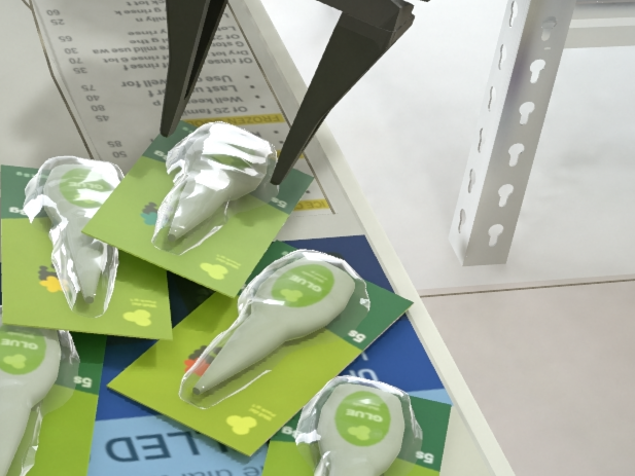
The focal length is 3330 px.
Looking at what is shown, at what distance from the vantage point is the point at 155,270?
1217 millimetres

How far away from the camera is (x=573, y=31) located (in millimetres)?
2524

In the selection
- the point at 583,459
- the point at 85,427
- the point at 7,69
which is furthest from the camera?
the point at 583,459

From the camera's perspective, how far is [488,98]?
257.6cm

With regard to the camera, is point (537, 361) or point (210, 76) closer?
point (210, 76)

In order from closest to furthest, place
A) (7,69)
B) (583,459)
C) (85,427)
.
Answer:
1. (85,427)
2. (7,69)
3. (583,459)

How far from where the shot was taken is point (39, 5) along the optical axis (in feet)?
4.459

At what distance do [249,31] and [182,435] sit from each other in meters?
0.257

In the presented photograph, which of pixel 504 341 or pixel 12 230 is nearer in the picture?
pixel 12 230

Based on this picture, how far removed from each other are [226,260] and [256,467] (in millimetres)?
92

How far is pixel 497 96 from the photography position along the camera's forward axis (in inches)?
100.72

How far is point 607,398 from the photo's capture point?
100.24 inches

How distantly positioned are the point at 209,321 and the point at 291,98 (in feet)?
0.504

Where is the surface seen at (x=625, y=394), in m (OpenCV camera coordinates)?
(0.235, 0.120, 2.554)

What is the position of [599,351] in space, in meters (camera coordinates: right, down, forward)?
(0.219, 0.088, 2.590)

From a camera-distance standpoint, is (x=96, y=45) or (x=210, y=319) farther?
(x=96, y=45)

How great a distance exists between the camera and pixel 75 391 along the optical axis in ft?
3.843

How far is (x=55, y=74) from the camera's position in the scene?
1.323 meters

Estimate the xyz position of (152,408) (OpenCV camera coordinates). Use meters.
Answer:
(-0.058, 0.060, 1.169)

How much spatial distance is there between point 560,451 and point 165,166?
1262mm

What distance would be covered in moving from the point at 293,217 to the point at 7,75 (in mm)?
134

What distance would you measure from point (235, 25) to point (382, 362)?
0.699 feet

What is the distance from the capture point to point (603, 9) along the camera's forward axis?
252.4 centimetres
